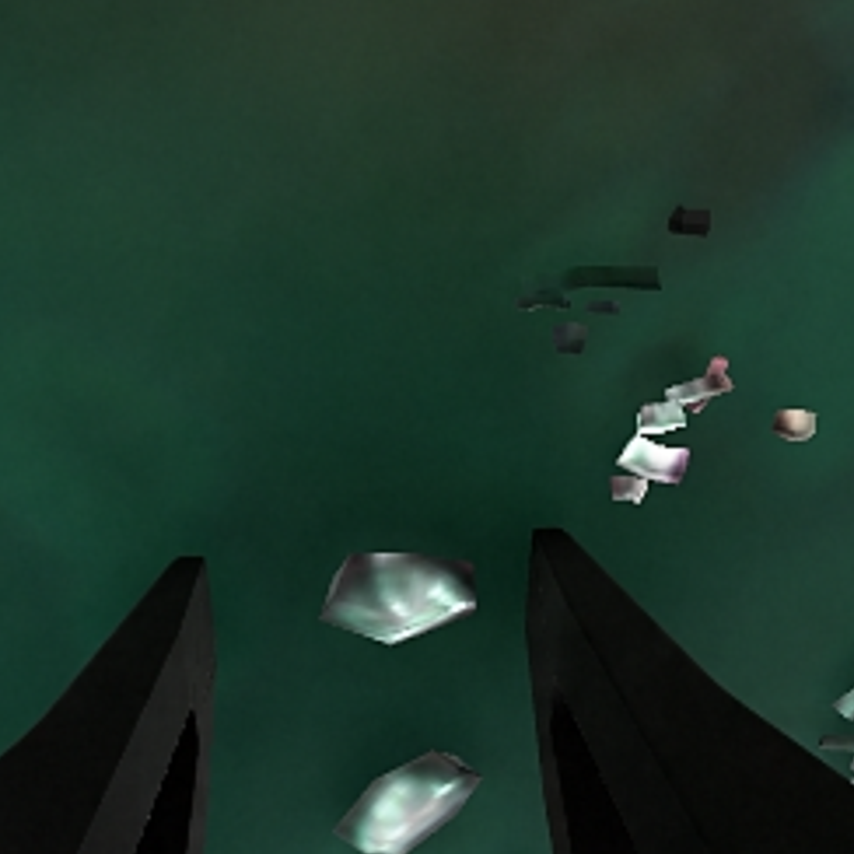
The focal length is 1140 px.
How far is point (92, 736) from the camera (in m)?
0.080
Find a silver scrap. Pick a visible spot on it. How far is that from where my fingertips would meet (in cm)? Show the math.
Where the fingertips would meet: pixel (367, 586), depth ≈ 11.7 cm
Silver scrap: pixel (404, 579), depth ≈ 11.2 cm
Forward = object depth - fingertip depth = 11.2 - 11.7 = -0.5 cm
Right of the fingertips ≈ 0.3 cm
Down from the fingertips ≈ -0.2 cm
Total distance = √(forward² + right² + down²) = √((-0.5)² + 0.3² + (-0.2)²) = 0.6 cm
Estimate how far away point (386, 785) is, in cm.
12.7
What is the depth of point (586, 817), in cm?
9.9
